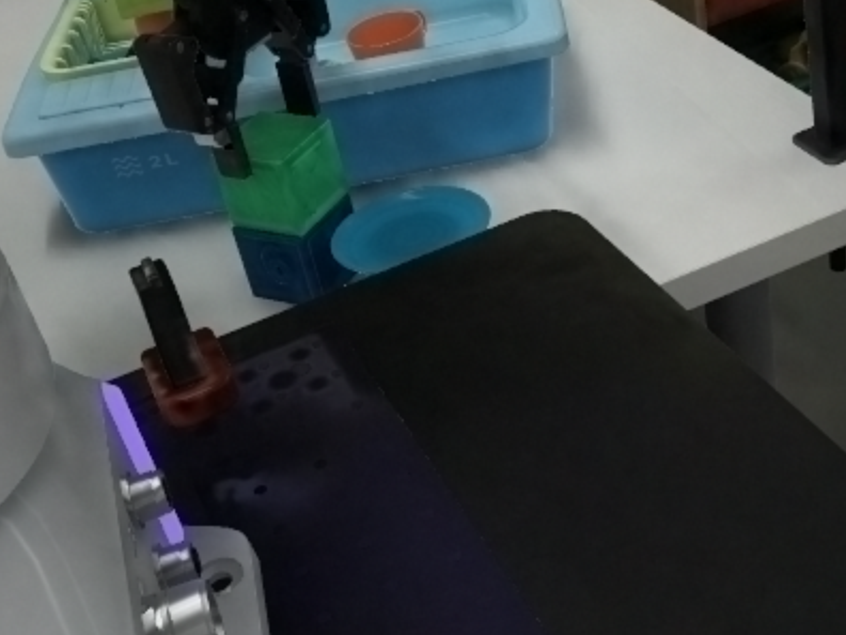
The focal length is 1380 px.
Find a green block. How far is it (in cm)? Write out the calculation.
Position in the image: (287, 199)
Opposite edges: (222, 190), (339, 158)
Apparent size = √((339 - 222)² + (190 - 158)²) = 121 px
True size ≈ 7.4 cm
Distance from the camera = focal length × true size / apparent size = 1380 × 7.4 / 121 = 84.4 cm
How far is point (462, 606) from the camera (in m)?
0.476
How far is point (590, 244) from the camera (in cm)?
67.0
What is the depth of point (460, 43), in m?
0.924
